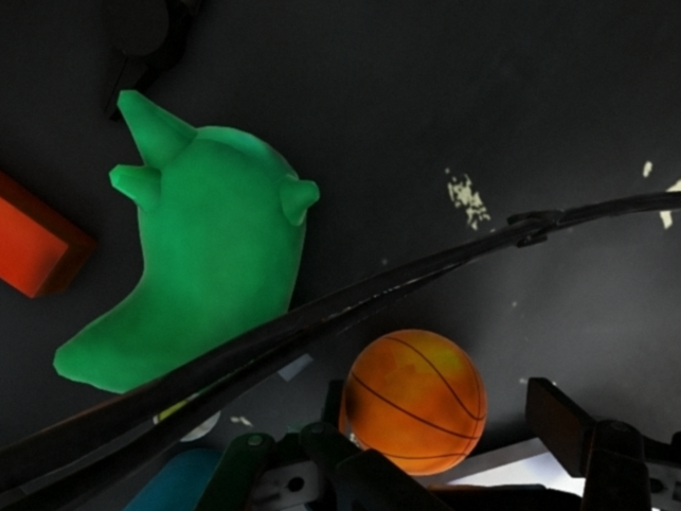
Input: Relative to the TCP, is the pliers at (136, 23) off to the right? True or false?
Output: false
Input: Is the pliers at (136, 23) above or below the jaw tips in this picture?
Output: above
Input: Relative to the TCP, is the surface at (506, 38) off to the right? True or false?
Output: true
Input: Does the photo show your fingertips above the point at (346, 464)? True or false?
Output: true
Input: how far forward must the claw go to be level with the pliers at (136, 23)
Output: 0.007 m
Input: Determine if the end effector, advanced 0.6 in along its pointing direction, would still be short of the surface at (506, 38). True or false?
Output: true
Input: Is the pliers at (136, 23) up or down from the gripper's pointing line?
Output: up
